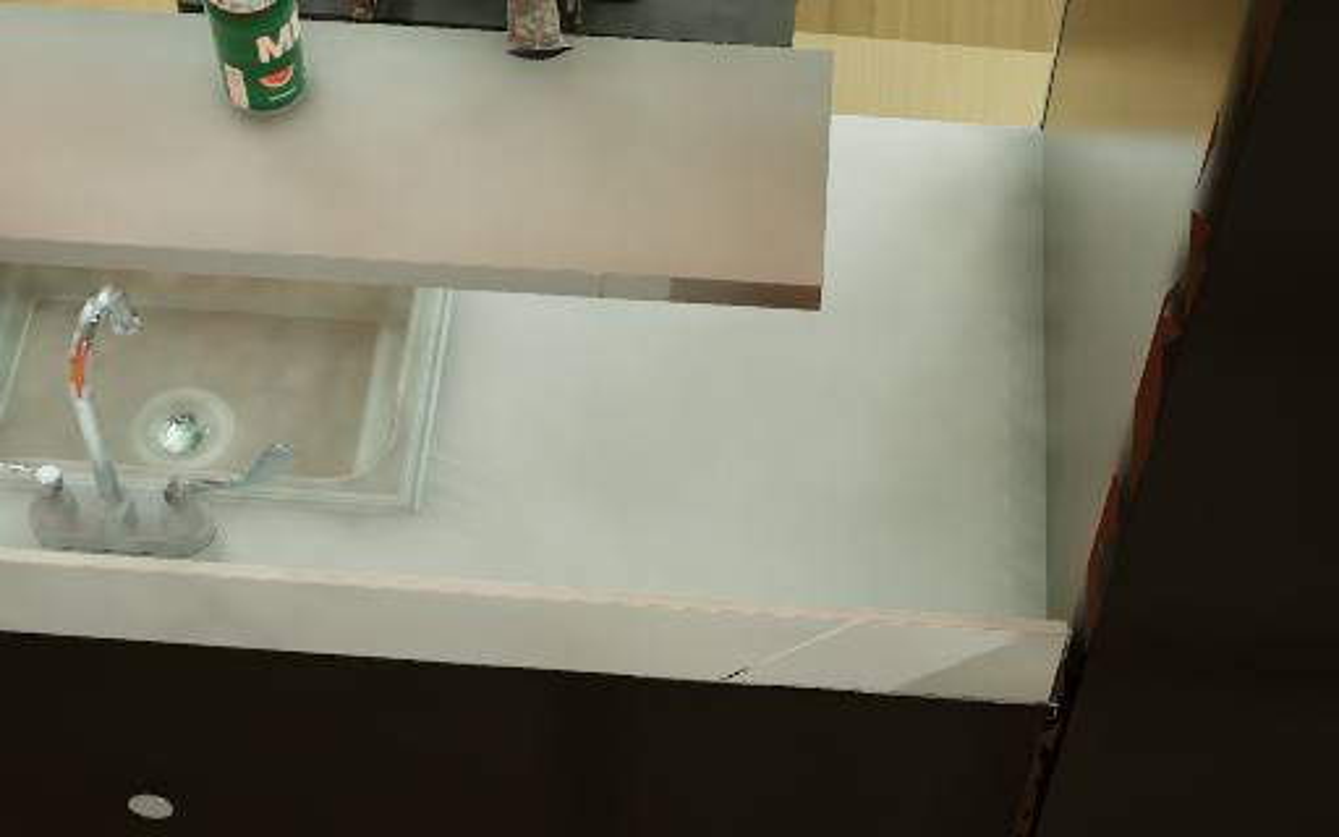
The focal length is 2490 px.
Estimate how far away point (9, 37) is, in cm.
167.1
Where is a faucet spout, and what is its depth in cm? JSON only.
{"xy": [105, 474], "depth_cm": 196.7}
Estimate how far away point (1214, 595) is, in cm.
181.6
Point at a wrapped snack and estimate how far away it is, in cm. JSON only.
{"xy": [537, 30], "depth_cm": 162.2}
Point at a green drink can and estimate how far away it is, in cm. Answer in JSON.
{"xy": [270, 27], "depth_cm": 156.5}
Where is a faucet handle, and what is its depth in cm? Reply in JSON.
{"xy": [270, 456], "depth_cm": 197.5}
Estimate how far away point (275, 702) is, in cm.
205.3
